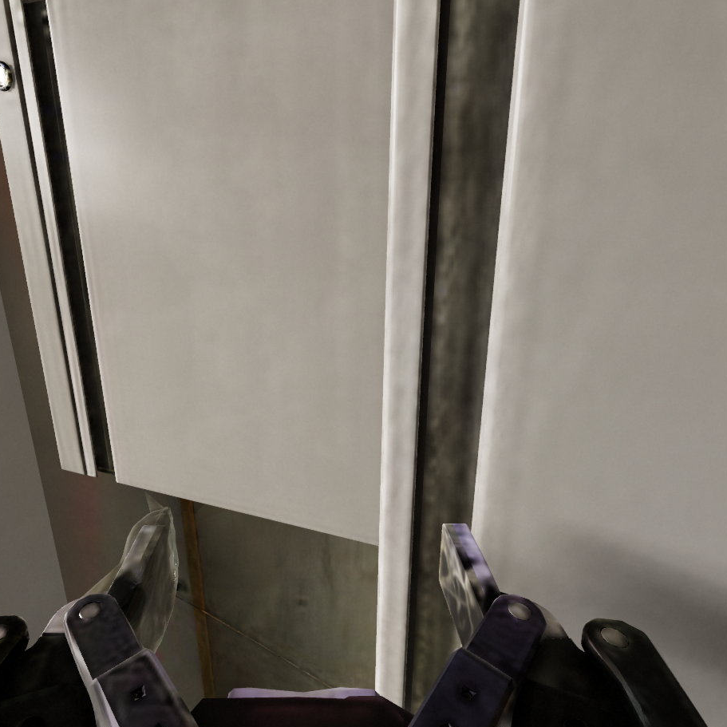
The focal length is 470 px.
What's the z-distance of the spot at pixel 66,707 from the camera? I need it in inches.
3.7 in

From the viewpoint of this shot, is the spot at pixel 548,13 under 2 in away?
no

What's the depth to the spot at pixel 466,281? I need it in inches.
6.4 in

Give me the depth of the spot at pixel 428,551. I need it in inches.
7.9 in

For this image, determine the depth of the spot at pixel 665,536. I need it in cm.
15.7 cm

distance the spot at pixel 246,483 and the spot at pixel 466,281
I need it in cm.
26.2 cm

